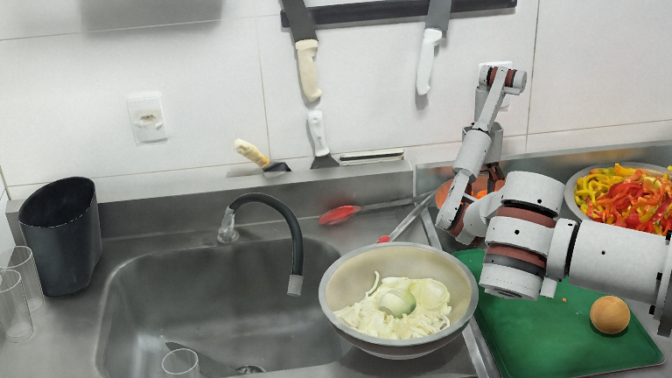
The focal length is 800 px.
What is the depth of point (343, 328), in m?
1.468
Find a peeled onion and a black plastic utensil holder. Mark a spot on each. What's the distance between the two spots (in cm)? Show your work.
Peeled onion: at (402, 304), depth ≈ 154.8 cm
Black plastic utensil holder: at (69, 224), depth ≈ 168.1 cm
Gap in the image plane ≈ 70.5 cm
Depth gap = 168.1 - 154.8 = 13.3 cm
Total distance = √(gap in the image plane² + depth gap²) = √(70.5² + 13.3²) = 71.7 cm
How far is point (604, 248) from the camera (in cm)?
105.4
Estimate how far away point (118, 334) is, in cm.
171.6
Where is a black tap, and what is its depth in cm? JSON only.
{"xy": [276, 206], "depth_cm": 169.1}
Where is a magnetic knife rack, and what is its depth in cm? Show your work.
Location: (322, 18)
Opposite edges: (309, 16), (428, 5)
Span in the image = √((428 - 309)² + (16 - 5)²) = 120 px
Physical span ≈ 25.9 cm
Depth = focal length · physical span / span in the image = 800 · 25.9 / 120 = 172.7 cm
